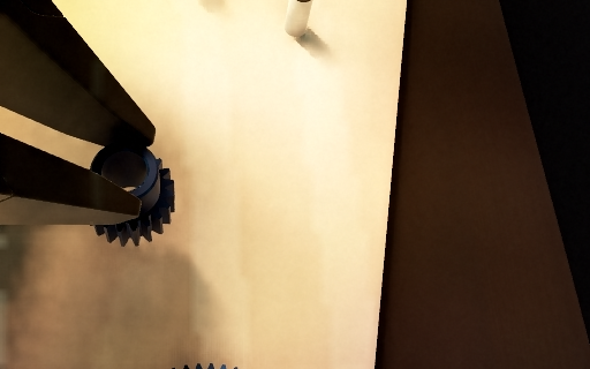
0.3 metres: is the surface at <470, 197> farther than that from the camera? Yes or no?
no
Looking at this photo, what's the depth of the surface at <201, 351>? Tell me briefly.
Somewhere near 0.197 metres.
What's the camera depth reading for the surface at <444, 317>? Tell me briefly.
Depth: 0.217 metres.
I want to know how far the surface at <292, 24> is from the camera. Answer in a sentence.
The depth is 0.240 metres.
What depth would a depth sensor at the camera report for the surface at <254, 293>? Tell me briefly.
Close to 0.205 metres.
